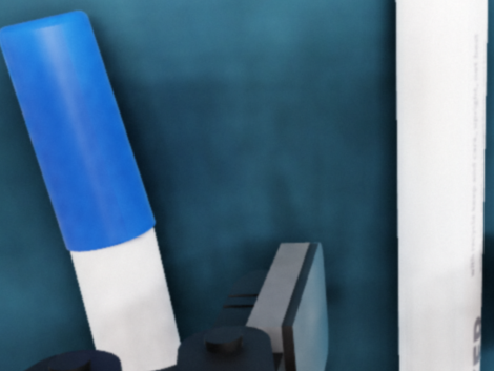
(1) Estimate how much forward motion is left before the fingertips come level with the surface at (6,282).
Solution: 1.2 centimetres
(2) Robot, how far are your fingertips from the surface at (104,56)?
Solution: 6.9 centimetres
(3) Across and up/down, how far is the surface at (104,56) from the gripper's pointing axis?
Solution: 5.4 centimetres to the left, 4.0 centimetres up
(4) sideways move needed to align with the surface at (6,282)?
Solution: 7.6 centimetres to the left
